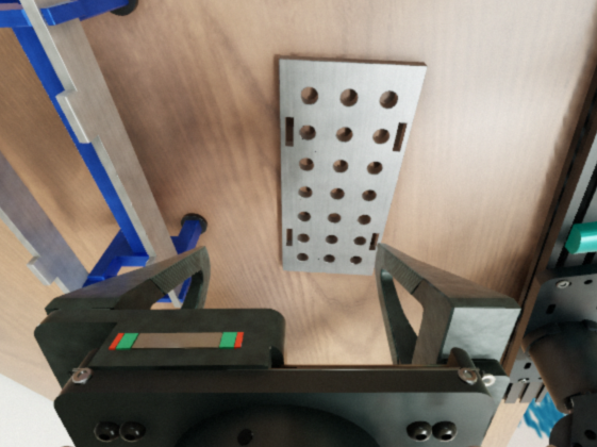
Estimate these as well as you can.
(1) How much distance separates the camera from the notched bar at (45, 250)? Report lengths in centimeters. Roughly is fine.
Solution: 20
(2) Is it the spot at pixel (27, 133) or the spot at pixel (308, 11) that's farther from the camera?
Solution: spot at pixel (27, 133)
(3) Could you figure out which of the plate at (387, 116) and the spot at pixel (29, 32) is farther away?
Solution: plate at (387, 116)
(4) Check whether the distance from the camera to the spot at pixel (128, 352) exceeds 4 cm. (yes/no)
Solution: Yes
(5) Can you tell if the spot at pixel (50, 231) is more than 10 cm away from the camera? (yes/no)
Solution: Yes
(6) Depth check: which is nearer the camera, the spot at pixel (554, 388) or the spot at pixel (3, 310)?
Solution: spot at pixel (554, 388)
(7) Checking: how far is the plate at (387, 116) from the spot at pixel (308, 11)? Report lengths in centimeters. Roughly is fine.
Solution: 7
